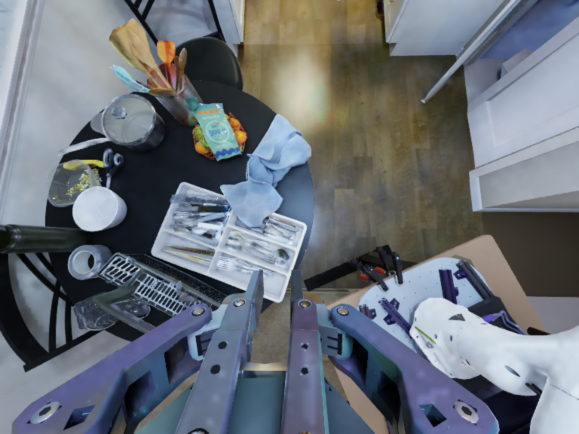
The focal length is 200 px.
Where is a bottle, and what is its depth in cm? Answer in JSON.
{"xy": [75, 239], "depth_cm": 71.0}
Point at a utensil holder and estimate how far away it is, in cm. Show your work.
Pixel: (182, 92)
Edge pixels: (144, 92), (174, 48)
Size in the image = √((174 - 144)² + (92 - 48)²) = 53 px
Actual size ≈ 17.5 cm
Depth = focal length · actual size / size in the image = 200 · 17.5 / 53 = 66.0 cm
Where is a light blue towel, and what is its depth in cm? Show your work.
Pixel: (273, 165)
Edge pixels: (236, 214), (300, 132)
Size in the image = √((300 - 236)² + (214 - 132)²) = 104 px
Actual size ≈ 41.6 cm
Depth = focal length · actual size / size in the image = 200 · 41.6 / 104 = 80.0 cm
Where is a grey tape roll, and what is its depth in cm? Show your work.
Pixel: (84, 251)
Edge pixels: (90, 245), (90, 278)
Size in the image = 278 - 245 = 33 px
Actual size ≈ 11.8 cm
Depth = focal length · actual size / size in the image = 200 · 11.8 / 33 = 71.5 cm
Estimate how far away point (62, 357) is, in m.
0.895
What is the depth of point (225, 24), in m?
1.436
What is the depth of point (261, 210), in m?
0.709
